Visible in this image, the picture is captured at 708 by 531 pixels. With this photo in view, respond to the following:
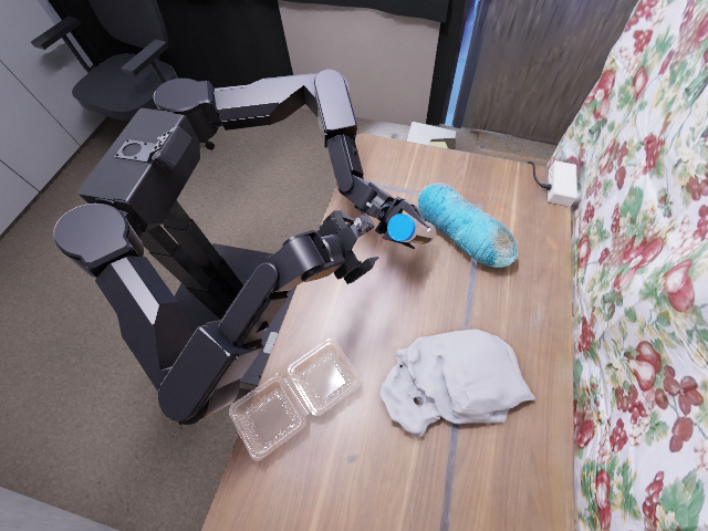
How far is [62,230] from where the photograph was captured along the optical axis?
70.8cm

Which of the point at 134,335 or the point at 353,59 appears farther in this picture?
the point at 353,59

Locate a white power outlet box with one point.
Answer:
(556, 183)

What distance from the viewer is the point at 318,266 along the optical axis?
1.990 feet

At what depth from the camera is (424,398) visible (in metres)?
0.824

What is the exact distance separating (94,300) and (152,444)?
2.799ft

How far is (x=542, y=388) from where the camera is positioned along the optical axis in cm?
84.1

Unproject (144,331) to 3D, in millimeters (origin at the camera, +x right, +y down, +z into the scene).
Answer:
(-376, 119, 680)

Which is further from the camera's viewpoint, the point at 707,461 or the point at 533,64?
the point at 533,64

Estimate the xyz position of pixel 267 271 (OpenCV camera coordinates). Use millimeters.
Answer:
(-140, 10, 605)

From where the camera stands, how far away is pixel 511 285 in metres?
0.972

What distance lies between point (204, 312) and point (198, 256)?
454 mm

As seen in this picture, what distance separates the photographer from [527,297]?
37.54 inches

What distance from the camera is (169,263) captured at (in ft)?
3.810

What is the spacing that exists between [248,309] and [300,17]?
211.2 centimetres

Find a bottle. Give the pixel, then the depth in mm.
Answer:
(423,232), 872 mm

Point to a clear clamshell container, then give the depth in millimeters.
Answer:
(330,365), 896 millimeters

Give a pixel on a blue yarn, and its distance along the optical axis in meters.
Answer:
(467,225), 0.958 meters

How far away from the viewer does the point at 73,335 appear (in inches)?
75.68

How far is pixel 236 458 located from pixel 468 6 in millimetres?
2242
